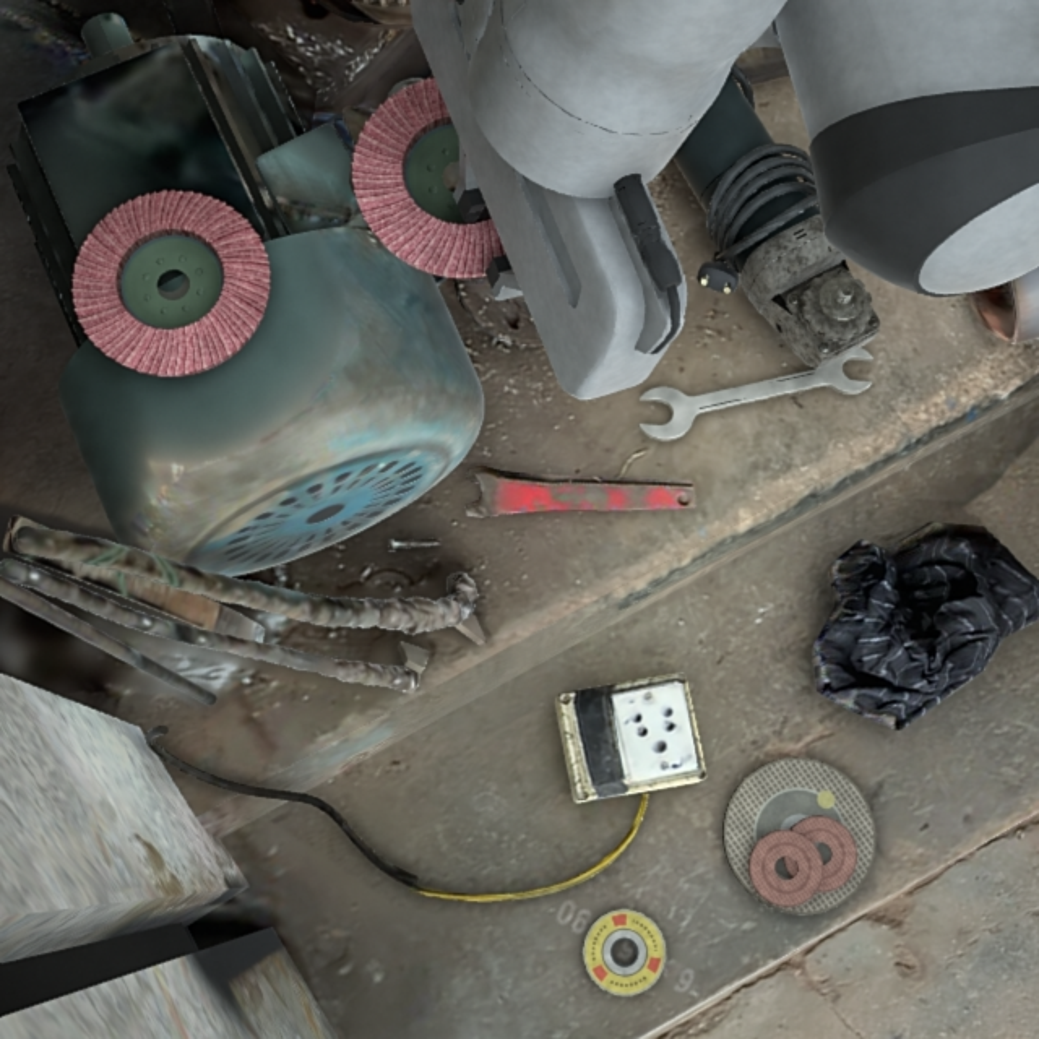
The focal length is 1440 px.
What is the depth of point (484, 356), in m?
1.01
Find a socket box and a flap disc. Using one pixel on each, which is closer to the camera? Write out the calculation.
Socket box: pixel (633, 752), depth ≈ 95.5 cm
Flap disc: pixel (125, 325), depth ≈ 74.6 cm
Depths: 74.6 < 95.5
Closer: flap disc
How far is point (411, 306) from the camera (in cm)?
80.9
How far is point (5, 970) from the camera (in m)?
0.53
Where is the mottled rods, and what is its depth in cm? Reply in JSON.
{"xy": [234, 630], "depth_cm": 92.1}
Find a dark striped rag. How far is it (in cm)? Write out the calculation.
Pixel: (880, 620)
Edges: (823, 696), (993, 536)
Apparent span = √((993 - 823)² + (696 - 536)²) = 233 px
Actual span ≈ 16.1 cm
Distance from the camera = focal length · actual span / apparent span = 1440 · 16.1 / 233 = 99.5 cm
